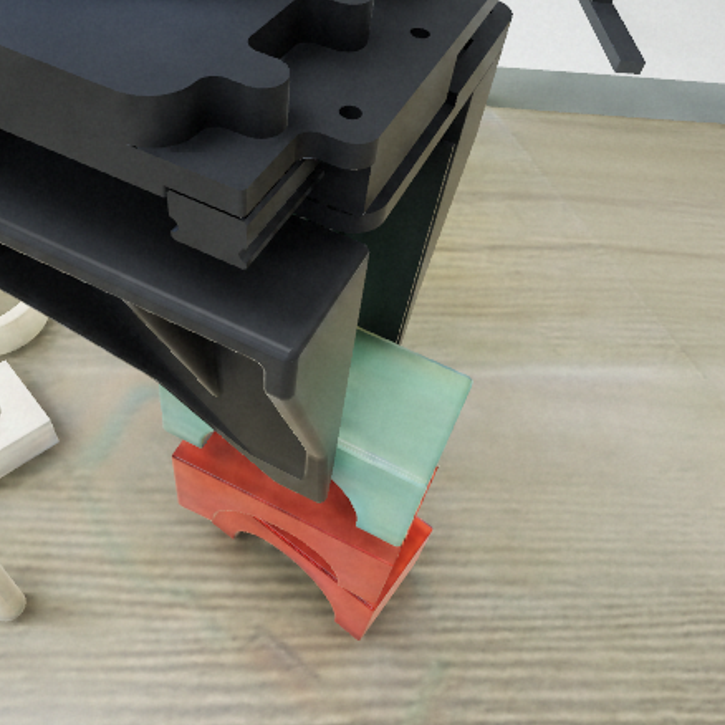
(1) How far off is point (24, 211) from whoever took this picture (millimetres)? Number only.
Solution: 83
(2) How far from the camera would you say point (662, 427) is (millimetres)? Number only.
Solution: 269
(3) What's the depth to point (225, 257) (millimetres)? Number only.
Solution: 71
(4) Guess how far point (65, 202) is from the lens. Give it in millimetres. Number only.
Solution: 85
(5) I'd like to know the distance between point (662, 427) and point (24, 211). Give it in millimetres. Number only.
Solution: 245
